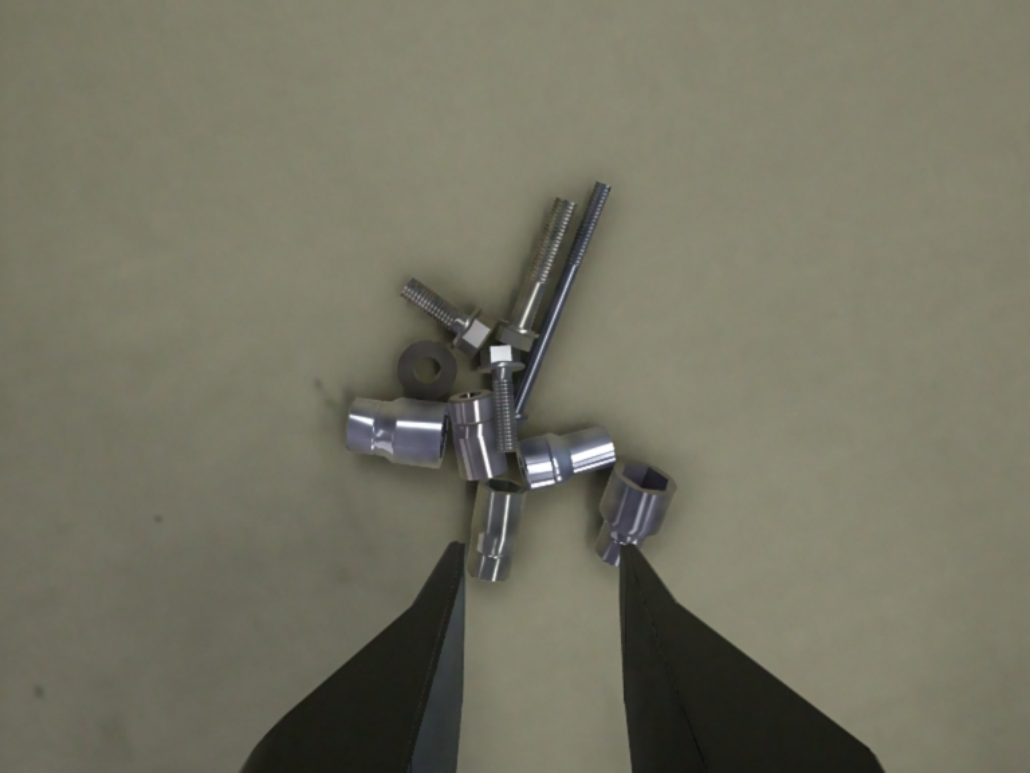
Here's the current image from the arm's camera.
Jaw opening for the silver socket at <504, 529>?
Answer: 12 mm.
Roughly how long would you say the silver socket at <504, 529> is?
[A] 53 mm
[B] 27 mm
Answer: B
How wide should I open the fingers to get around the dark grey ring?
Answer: 15 mm.
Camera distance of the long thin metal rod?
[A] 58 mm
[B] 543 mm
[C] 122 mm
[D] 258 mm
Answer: D
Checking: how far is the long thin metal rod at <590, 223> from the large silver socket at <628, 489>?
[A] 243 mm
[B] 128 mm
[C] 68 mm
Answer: C
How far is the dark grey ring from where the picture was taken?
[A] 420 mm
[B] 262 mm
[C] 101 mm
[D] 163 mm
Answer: B
